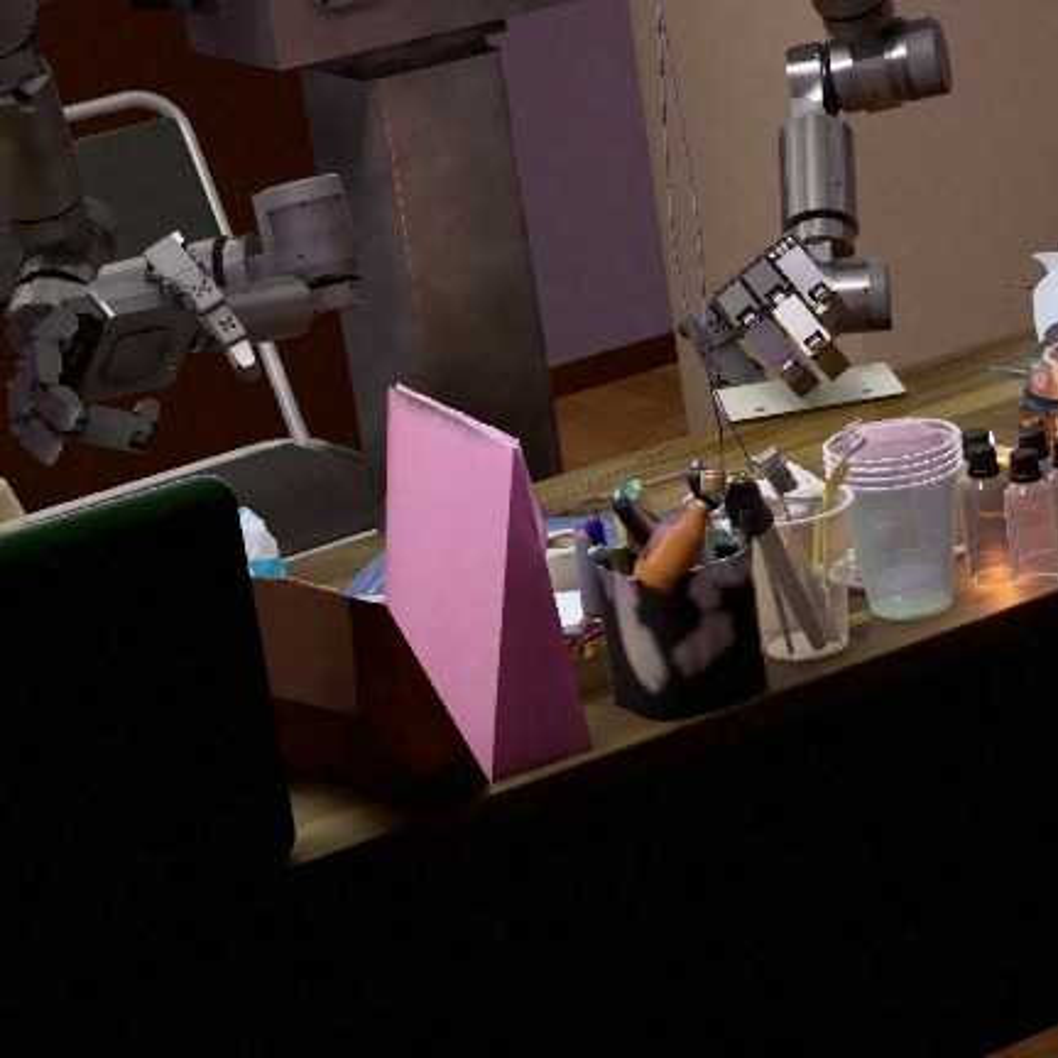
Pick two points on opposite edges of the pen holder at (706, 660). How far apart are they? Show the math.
Physical size ~ 13.7 cm
Edge pixels: (663, 522), (728, 704)
Apparent size = sqrt((728 - 663)**2 + (704 - 522)**2) = 193 px
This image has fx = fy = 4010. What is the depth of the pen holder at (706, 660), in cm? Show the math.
Distance = focal length * physical size / apparent size = 4010 * 13.7 / 193 = 284.6 cm
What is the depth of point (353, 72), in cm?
348.7
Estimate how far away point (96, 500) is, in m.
4.132
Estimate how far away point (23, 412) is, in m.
3.015
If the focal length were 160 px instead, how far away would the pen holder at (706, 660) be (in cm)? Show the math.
Distance = focal length * physical size / apparent size = 160 * 13.7 / 193 = 11.4 cm
